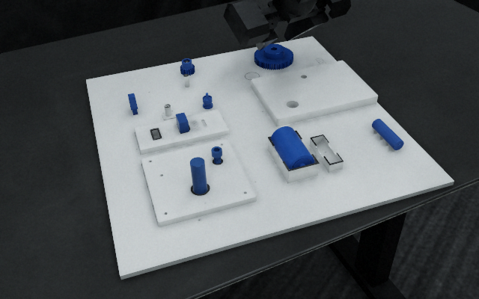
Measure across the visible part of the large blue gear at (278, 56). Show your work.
Actual size ≈ 6.1 cm
Edges: (254, 56), (293, 56)
Apparent size = 293 − 254 = 39 px
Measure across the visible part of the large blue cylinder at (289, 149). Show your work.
Actual size ≈ 3.2 cm
Edges: (279, 156), (302, 141)
Apparent size = √((302 − 279)² + (156 − 141)²) = 27 px
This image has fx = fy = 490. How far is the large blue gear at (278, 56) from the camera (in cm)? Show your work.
Depth = focal length × actual size / apparent size = 490 × 6.1 / 39 = 76.6 cm
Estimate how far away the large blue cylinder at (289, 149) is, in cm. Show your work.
Depth = focal length × actual size / apparent size = 490 × 3.2 / 27 = 58.1 cm
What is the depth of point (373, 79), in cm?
74.1
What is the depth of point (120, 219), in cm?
53.2
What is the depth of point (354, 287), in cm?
132.2
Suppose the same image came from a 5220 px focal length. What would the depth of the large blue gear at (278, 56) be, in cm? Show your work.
Depth = focal length × actual size / apparent size = 5220 × 6.1 / 39 = 816.5 cm
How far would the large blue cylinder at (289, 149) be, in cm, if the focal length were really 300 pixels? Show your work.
Depth = focal length × actual size / apparent size = 300 × 3.2 / 27 = 35.6 cm
